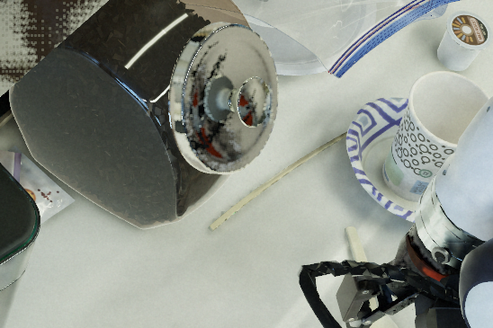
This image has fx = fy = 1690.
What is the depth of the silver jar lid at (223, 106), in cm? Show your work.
Actual size ≈ 13.0 cm
Edges: (223, 21), (223, 174)
Size in pixels = 174 − 21 = 153 px
Depth = focal length × actual size / size in pixels = 1690 × 13.0 / 153 = 143.6 cm
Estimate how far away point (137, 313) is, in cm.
148.2
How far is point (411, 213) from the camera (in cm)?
159.3
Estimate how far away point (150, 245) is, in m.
1.523
